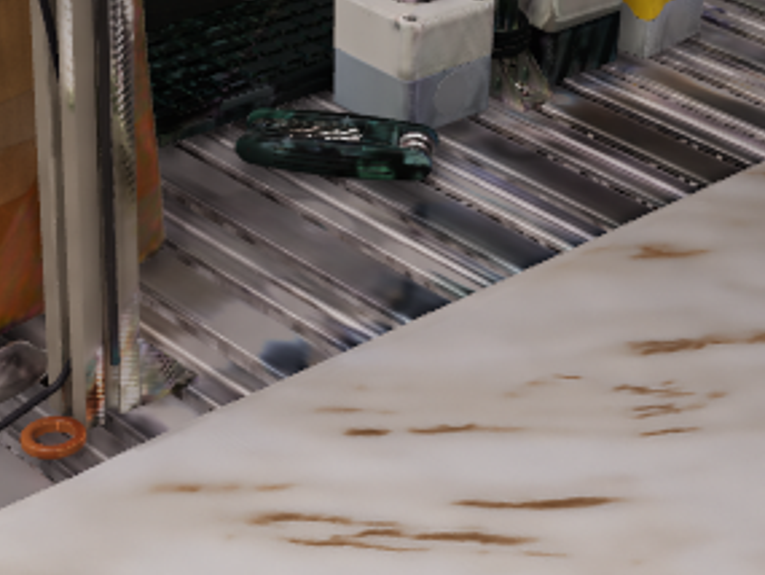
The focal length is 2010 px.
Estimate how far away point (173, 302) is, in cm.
101.4
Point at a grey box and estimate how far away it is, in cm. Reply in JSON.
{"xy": [436, 71], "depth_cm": 118.8}
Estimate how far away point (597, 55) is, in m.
1.300
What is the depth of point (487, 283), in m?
1.054
